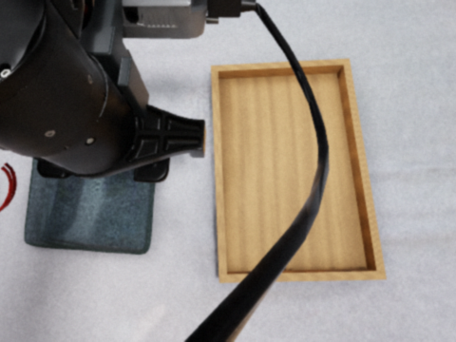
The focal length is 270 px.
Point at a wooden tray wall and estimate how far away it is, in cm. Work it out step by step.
Location: (356, 136)
Opposite edges: (342, 66), (376, 270)
Size in the image = √((376 − 342)² + (270 − 66)²) = 207 px
Real size ≈ 22.2 cm
Depth = focal length × real size ÷ size in the image = 270 × 22.2 ÷ 207 = 29.0 cm
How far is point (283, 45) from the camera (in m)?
0.157
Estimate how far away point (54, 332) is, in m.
0.284
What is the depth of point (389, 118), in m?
0.319
